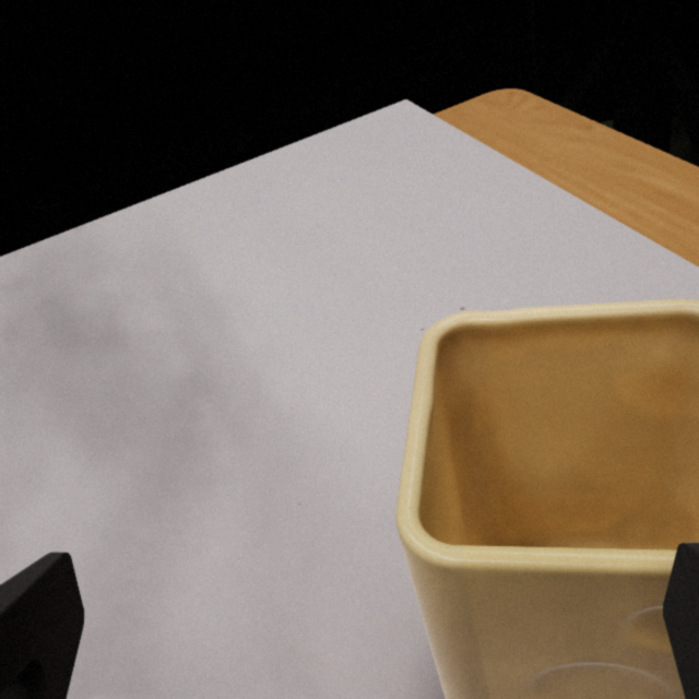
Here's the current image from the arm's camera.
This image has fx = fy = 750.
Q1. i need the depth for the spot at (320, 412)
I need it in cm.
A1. Its depth is about 34.7 cm.

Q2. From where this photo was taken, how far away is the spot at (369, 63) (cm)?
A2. It's 151.2 cm away.

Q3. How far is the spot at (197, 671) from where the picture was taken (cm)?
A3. About 26.1 cm from the camera.

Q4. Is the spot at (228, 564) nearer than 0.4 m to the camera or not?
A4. Yes

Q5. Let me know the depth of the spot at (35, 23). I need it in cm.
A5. 127.7 cm.

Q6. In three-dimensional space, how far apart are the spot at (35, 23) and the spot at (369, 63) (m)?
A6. Looks like 0.625 m.

